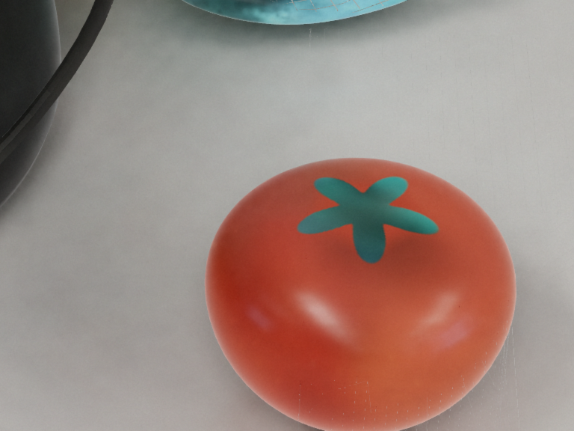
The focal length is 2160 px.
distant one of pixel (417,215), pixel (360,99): pixel (360,99)
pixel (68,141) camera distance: 51.1 cm
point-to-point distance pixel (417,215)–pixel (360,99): 11.4 cm
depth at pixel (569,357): 46.1 cm
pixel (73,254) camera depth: 48.0 cm
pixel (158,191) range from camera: 49.8 cm
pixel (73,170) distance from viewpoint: 50.2 cm
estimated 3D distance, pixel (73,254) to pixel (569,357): 11.2 cm
